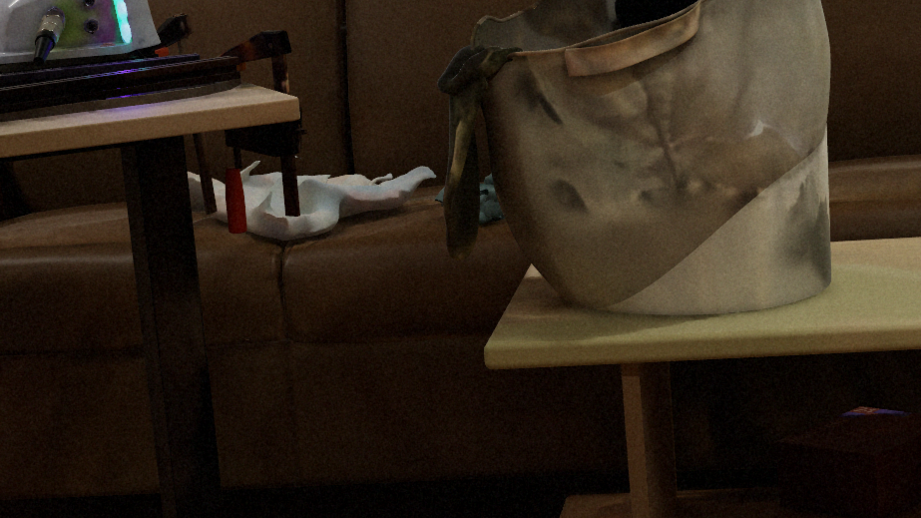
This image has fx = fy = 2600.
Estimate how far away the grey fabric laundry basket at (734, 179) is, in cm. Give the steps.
Actual size ≈ 38.8 cm
Edge pixels: (486, 133), (828, 110)
Size in pixels = sqrt((828 - 486)^2 + (133 - 110)^2) = 343 px
Depth = focal length * actual size / size in pixels = 2600 * 38.8 / 343 = 294.1 cm
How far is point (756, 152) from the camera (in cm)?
286.2
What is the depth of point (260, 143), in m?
3.013
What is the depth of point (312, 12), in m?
4.083
